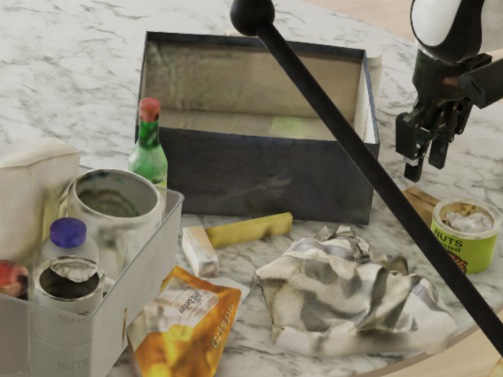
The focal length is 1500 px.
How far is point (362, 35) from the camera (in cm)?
237.0
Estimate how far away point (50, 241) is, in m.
1.630
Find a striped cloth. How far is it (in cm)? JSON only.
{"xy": [348, 314], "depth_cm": 173.0}
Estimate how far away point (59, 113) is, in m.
2.089
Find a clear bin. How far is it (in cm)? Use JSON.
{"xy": [63, 361], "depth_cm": 157.7}
